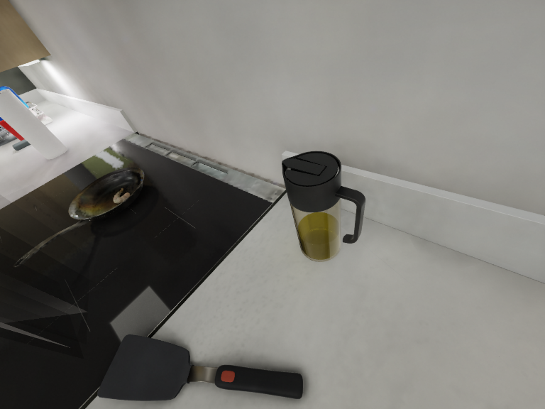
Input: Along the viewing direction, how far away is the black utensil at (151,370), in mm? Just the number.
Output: 328
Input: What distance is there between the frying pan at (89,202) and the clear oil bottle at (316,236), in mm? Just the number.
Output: 709
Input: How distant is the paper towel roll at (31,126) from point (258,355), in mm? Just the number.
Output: 1304
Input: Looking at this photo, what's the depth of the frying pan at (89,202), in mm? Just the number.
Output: 686
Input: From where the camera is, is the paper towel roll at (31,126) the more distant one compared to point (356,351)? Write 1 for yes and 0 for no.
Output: 1
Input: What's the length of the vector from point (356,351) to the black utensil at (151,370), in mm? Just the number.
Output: 291
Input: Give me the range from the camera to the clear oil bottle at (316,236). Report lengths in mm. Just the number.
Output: 349
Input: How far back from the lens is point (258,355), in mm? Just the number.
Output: 327
